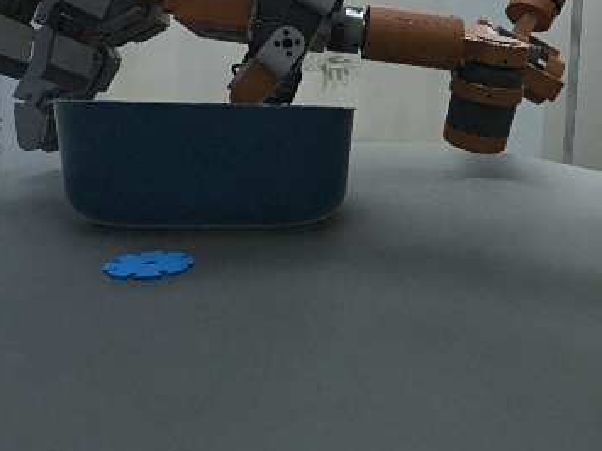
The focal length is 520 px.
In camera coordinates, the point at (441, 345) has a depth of one hundred forty-three millimetres.
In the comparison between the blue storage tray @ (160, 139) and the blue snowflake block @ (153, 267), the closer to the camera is the blue snowflake block.
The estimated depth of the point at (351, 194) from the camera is three hundred eighty-three millimetres.
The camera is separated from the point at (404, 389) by one hundred twenty-three millimetres.
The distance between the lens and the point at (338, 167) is two hundred seventy-four millimetres.
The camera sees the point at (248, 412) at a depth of one hundred seventeen millimetres.
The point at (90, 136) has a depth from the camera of two hundred fifty-six millimetres.
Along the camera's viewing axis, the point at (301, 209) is two hundred sixty-six millimetres out.
